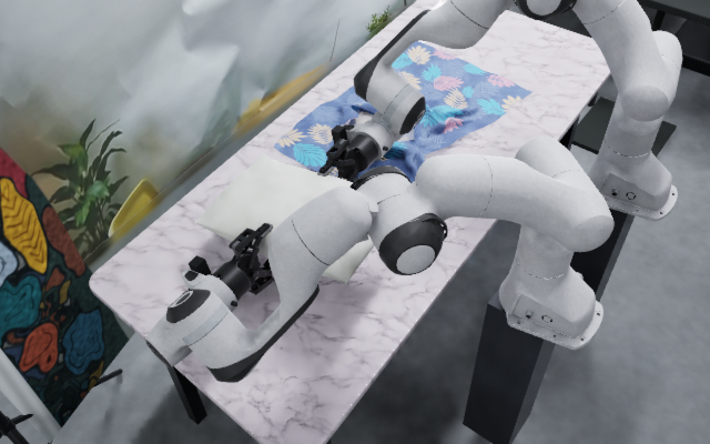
Please report how much more distance separates the camera from point <539, 42> than from point <92, 177>. In metres, please. Return JSON. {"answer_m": 0.47}
Of the two, point <558, 422> and point <513, 168>, which one is farther back? Return JSON. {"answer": "point <558, 422>"}
Determine whether point <143, 228> or point <371, 261> is closer to the camera. Return JSON. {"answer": "point <371, 261>"}
Estimate the camera's range to point <393, 76>. In metres, please. Return JSON. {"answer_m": 1.58}
What's the 3D distance point <558, 422> to point <92, 177>? In metres, please. Return JSON. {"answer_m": 1.53}
